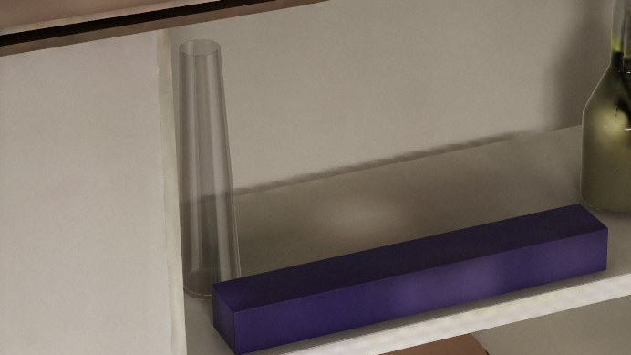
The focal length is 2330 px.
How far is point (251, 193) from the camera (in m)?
1.810
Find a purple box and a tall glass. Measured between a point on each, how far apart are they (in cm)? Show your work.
Purple box: pixel (258, 324), depth ~ 158.9 cm
Tall glass: pixel (216, 197), depth ~ 162.7 cm
Gap across the image ~ 9.2 cm
Depth gap = 162.7 - 158.9 = 3.8 cm
Straight-line distance = sqrt(gap across the image**2 + depth gap**2) = sqrt(9.2**2 + 3.8**2) = 10.0 cm
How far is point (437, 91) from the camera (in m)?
1.841
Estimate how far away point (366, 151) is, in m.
1.837
